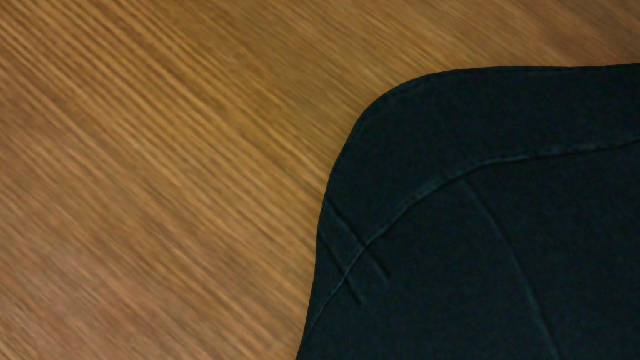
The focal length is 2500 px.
> If I drew a straight line from point <172, 54> to point <53, 340>, how long would it be, in mm?
The vector from point <172, 54> to point <53, 340> has a length of 89 millimeters.
> Does point <190, 347> fall at a range of less than 420 millimeters from the camera? Yes or no?
No.
> Report the depth value at point <577, 61>. Measure in mm.
The picture puts point <577, 61> at a depth of 610 millimeters.
> Is point <172, 54> in excess of 400 millimeters from the lens? Yes or no?
Yes.
> How far apart, point to point, are point <289, 46> and point <577, 61>, in mm?
Going straight from point <289, 46> to point <577, 61> covers 71 millimeters.
> What distance is there between point <511, 153> and point <94, 142>, in mm?
The Euclidean distance from point <511, 153> to point <94, 142> measures 102 millimeters.
> Compute the depth of point <289, 46> in camera coordinates. Measure in mm.
Point <289, 46> appears at a camera distance of 620 millimeters.
